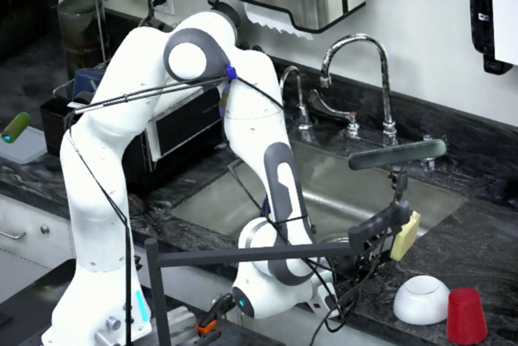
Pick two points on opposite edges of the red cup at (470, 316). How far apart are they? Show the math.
Actual span ≈ 6.8 cm
Opposite edges: (447, 316), (484, 316)
Span in the image = 484 − 447 = 37 px
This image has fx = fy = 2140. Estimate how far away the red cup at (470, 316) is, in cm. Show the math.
Distance = focal length × actual span / span in the image = 2140 × 6.8 / 37 = 393.3 cm
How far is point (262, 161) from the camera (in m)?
3.84
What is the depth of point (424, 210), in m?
4.58
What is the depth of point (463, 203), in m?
4.49
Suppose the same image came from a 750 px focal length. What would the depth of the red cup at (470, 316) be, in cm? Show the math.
Distance = focal length × actual span / span in the image = 750 × 6.8 / 37 = 137.8 cm
